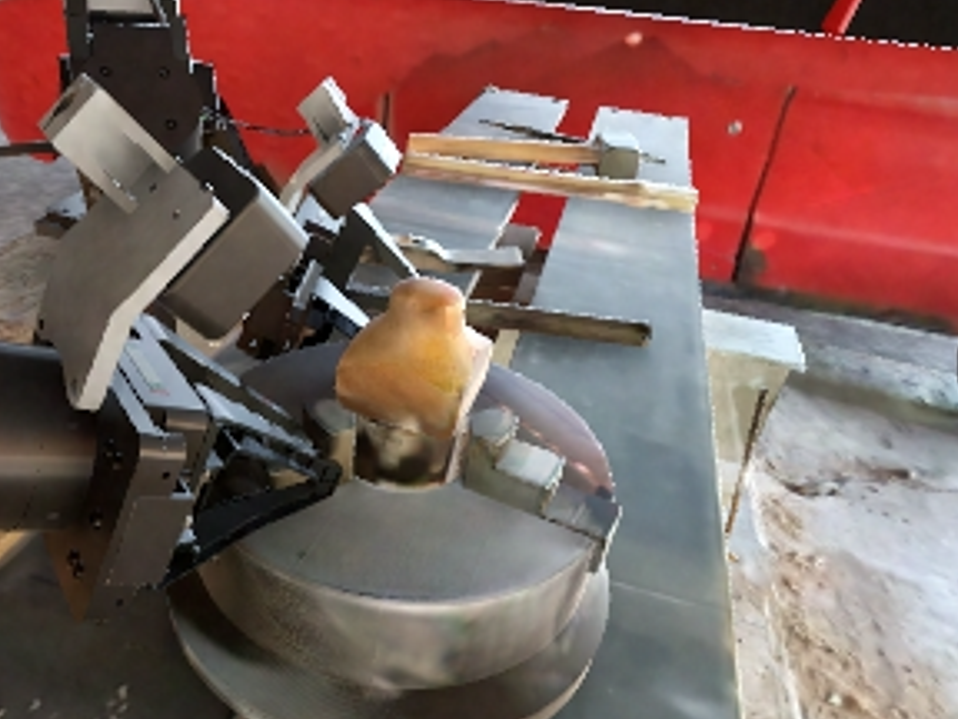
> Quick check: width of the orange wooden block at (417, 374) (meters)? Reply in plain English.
Edge to edge, the orange wooden block at (417, 374) spans 0.050 m.
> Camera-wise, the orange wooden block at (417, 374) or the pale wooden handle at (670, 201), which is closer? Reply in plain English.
Measured from the camera, the closer of the orange wooden block at (417, 374) and the pale wooden handle at (670, 201) is the orange wooden block.
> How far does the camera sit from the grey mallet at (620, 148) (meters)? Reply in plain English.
Seen from the camera, the grey mallet at (620, 148) lies at a depth of 0.922 m.
